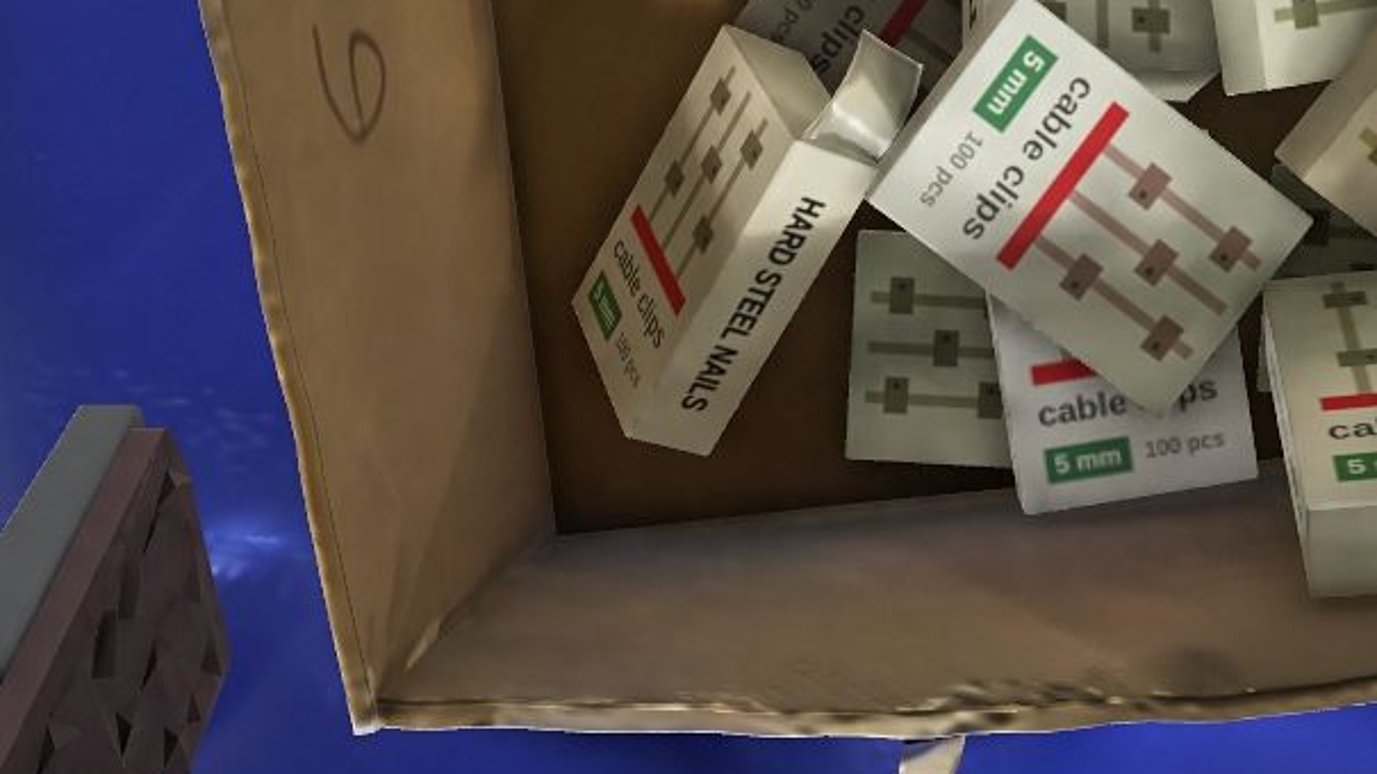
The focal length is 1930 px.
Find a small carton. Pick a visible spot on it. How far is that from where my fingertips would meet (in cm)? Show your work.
Where the fingertips would meet: at (983, 543), depth ≈ 11.9 cm
Small carton: at (1075, 140), depth ≈ 46.3 cm
Ahead = object depth - fingertip depth = 46.3 - 11.9 = 34.4 cm
Right of the fingertips ≈ 4.2 cm
Down from the fingertips ≈ -6.2 cm
Distance = sqrt(ahead^2 + right^2 + down^2) = sqrt(34.4^2 + 4.2^2 + (-6.2)^2) = 35.2 cm
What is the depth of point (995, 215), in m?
0.464
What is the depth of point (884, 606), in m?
0.438
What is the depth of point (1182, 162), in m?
0.467
